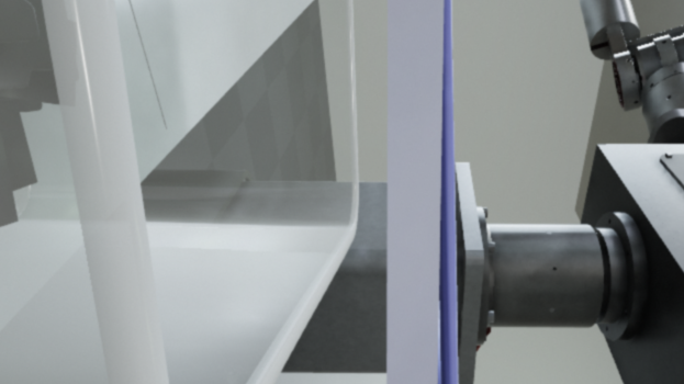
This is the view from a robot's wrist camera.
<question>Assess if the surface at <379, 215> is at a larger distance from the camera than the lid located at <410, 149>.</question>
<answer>Yes.</answer>
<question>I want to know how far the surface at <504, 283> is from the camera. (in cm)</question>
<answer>About 43 centimetres.</answer>
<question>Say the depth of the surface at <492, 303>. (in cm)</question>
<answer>About 44 centimetres.</answer>
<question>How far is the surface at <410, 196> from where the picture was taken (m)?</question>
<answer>About 0.11 metres.</answer>
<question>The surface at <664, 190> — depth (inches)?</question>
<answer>About 18 inches.</answer>
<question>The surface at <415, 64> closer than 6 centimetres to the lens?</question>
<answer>No.</answer>
